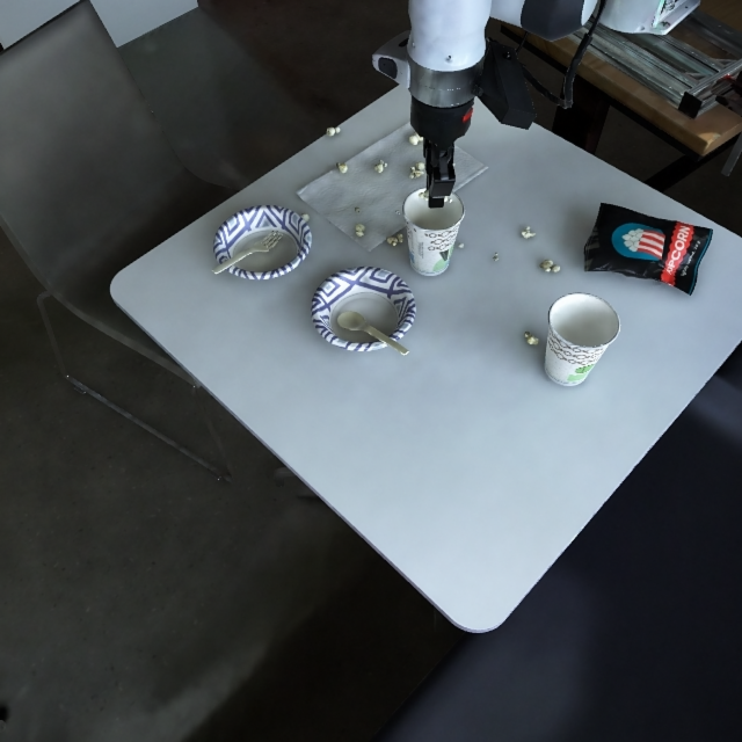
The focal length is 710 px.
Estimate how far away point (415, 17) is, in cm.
74.1
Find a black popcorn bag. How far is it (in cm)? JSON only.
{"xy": [627, 254], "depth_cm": 104.9}
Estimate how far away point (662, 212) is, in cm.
114.6
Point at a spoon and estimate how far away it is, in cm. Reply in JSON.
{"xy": [354, 318], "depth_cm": 103.8}
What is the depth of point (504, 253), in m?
1.11
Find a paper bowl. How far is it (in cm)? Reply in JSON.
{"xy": [348, 285], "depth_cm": 105.4}
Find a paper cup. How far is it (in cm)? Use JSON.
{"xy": [581, 321], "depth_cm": 95.3}
